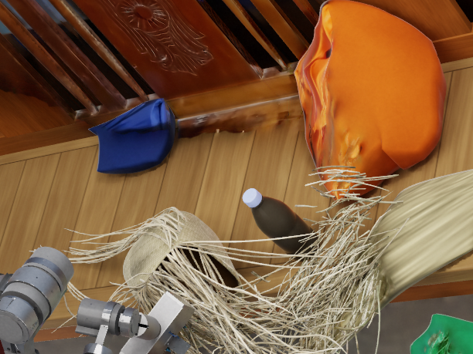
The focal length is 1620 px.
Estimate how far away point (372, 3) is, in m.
3.138
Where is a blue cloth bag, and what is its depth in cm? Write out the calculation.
Pixel: (135, 145)
Edge pixels: (98, 159), (175, 121)
Size in the image = √((175 - 98)² + (159 - 121)²) = 86 px
True size ≈ 20.2 cm
Distance from the camera = focal length × true size / size in the image = 1620 × 20.2 / 86 = 380.5 cm
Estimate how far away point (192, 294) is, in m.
3.023
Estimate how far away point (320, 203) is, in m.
3.229
